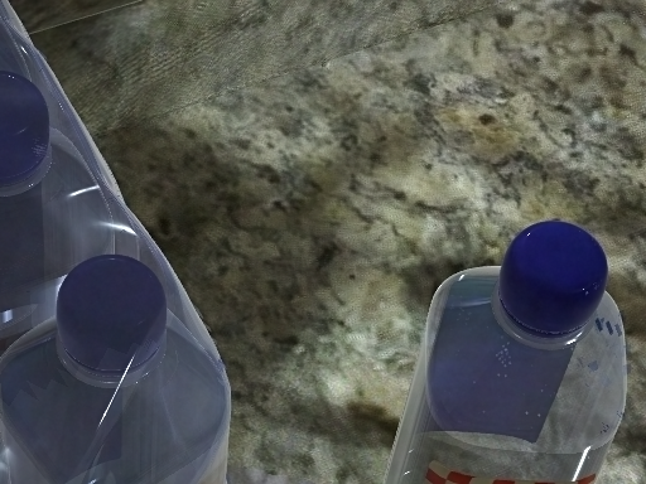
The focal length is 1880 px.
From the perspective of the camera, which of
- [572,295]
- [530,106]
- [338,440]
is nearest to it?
[572,295]

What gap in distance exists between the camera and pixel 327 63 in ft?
2.657

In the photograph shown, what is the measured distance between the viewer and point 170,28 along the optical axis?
0.743m

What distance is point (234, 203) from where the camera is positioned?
2.500ft

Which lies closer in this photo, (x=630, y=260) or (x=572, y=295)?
(x=572, y=295)

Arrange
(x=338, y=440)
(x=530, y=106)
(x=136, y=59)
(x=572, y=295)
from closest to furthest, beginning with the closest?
(x=572, y=295) < (x=338, y=440) < (x=136, y=59) < (x=530, y=106)

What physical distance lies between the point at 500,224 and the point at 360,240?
0.059 m

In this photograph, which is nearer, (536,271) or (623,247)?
(536,271)

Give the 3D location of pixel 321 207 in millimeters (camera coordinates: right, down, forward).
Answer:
(-1, -14, 765)

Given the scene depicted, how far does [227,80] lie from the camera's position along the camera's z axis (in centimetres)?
78.8

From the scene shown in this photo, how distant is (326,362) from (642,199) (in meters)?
0.159

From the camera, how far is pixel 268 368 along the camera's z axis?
28.27 inches

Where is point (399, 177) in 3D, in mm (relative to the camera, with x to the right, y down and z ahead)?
(32, -27, 778)

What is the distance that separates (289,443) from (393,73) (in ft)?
0.621

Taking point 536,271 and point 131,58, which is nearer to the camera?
point 536,271

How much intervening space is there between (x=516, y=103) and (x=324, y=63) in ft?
0.277

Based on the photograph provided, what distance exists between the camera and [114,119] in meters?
0.772

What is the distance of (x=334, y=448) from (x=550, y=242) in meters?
0.189

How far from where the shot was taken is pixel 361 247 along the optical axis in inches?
29.73

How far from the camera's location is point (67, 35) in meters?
0.717

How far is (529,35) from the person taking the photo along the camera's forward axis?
32.68 inches

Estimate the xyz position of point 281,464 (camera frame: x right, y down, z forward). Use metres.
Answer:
(-0.015, 0.083, 0.695)

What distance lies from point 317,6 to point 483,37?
89mm
